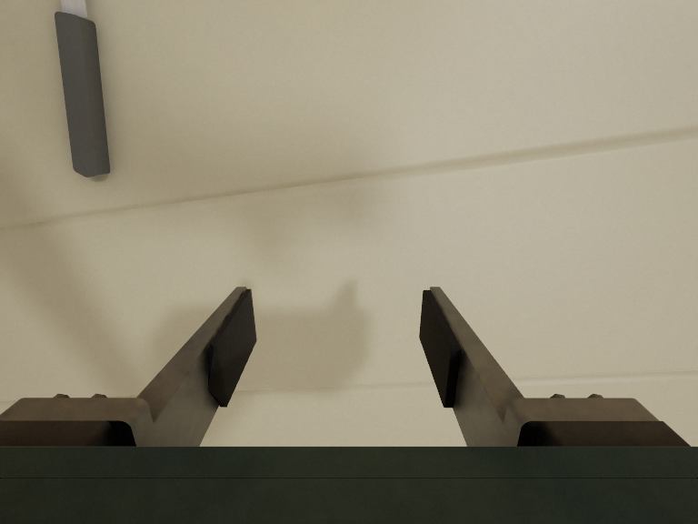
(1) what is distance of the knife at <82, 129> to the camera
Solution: The z-distance from the camera to the knife at <82, 129> is 228 millimetres.
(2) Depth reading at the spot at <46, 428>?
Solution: In camera coordinates, the spot at <46, 428> has a depth of 63 millimetres.
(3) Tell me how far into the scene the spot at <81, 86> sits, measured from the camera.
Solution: The camera sees the spot at <81, 86> at a depth of 218 millimetres.
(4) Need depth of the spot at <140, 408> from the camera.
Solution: From where the picture was taken, the spot at <140, 408> is about 69 millimetres away.
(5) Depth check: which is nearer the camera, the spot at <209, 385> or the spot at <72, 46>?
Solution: From the camera's viewpoint, the closer of the spot at <209, 385> and the spot at <72, 46> is the spot at <209, 385>.
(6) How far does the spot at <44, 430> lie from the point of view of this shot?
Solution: The estimated depth of the spot at <44, 430> from the camera is 62 millimetres.
